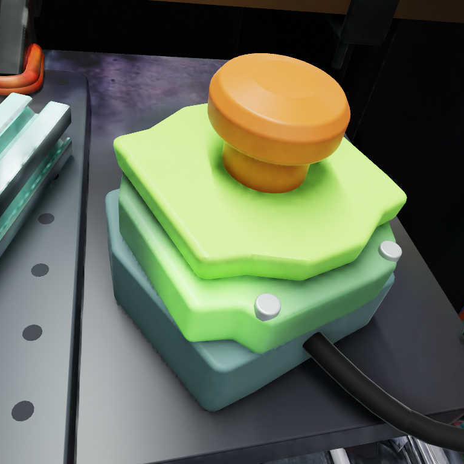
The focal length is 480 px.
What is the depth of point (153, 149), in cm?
14.6
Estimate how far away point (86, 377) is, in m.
0.157
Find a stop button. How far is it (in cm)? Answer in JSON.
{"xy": [257, 255], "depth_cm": 12.5}
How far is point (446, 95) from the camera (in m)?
0.718
